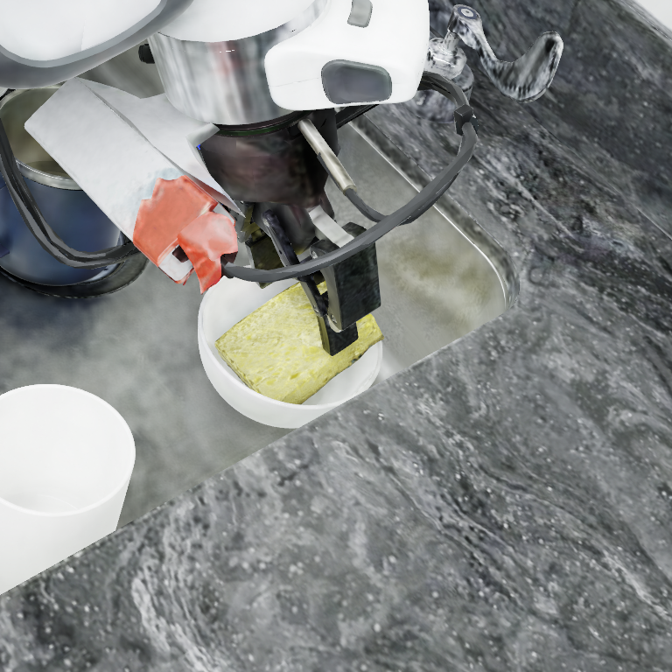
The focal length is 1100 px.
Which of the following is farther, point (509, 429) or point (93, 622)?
point (509, 429)

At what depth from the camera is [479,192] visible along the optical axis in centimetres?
67.3

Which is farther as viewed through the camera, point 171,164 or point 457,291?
point 457,291

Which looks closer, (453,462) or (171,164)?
(171,164)

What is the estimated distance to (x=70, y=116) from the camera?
53.3 centimetres

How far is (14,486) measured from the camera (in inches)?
23.42

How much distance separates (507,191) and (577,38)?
11.2 cm

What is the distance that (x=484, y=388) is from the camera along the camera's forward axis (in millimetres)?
567

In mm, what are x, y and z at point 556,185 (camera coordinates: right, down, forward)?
(141, -97, 703)

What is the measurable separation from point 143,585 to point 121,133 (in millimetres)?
209

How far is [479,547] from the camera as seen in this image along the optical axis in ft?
1.64

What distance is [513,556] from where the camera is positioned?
0.50 m

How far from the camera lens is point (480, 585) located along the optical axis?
19.19 inches

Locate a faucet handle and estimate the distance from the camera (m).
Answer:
(517,80), 0.620 m

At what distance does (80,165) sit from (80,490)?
0.19 metres

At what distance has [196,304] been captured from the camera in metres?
0.74

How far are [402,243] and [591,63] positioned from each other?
0.17m

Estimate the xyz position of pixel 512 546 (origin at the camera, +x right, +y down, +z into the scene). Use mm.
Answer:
(81, 97, 507)
